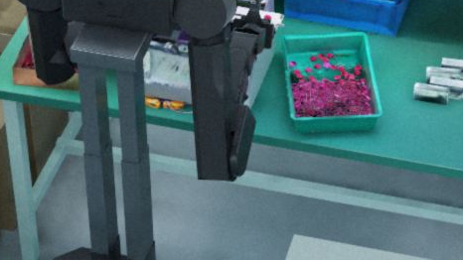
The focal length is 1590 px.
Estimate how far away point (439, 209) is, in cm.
470.6
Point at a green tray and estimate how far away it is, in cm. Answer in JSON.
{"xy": [359, 44], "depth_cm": 442.6}
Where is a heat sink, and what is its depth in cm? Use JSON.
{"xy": [450, 64], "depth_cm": 433.9}
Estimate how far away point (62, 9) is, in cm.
376.7
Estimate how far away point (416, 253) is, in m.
4.844
